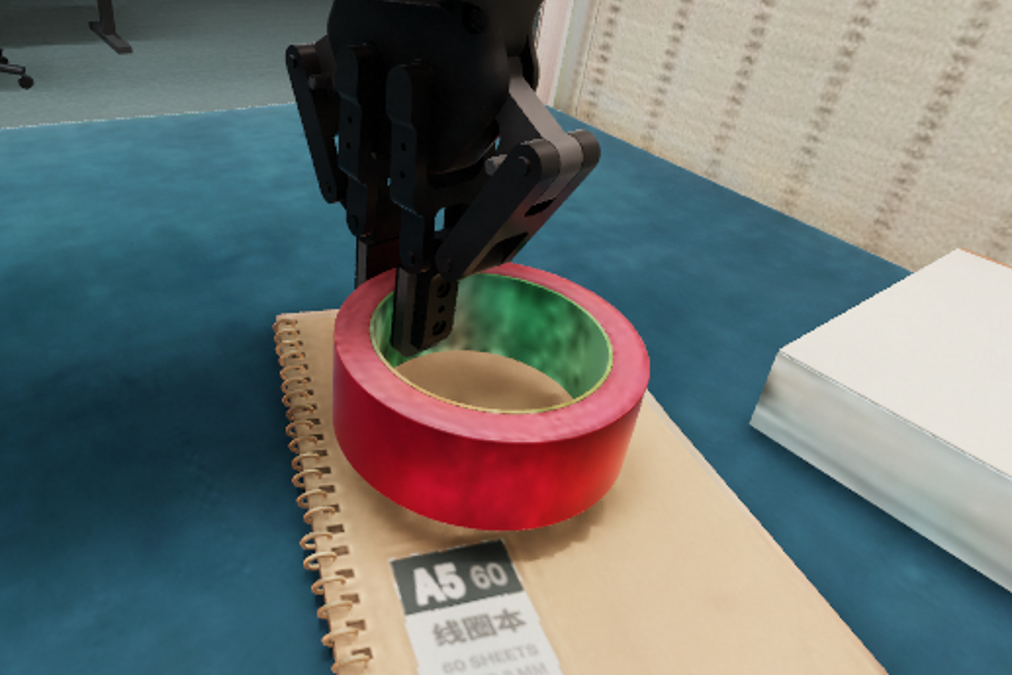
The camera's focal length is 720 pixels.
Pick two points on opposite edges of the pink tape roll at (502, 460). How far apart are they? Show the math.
Actual span ≈ 9.5 cm
Opposite edges: (333, 396), (643, 396)
Span in pixels = 643 - 333 = 310 px
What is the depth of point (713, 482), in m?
0.257
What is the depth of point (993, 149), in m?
0.441
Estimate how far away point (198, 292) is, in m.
0.354
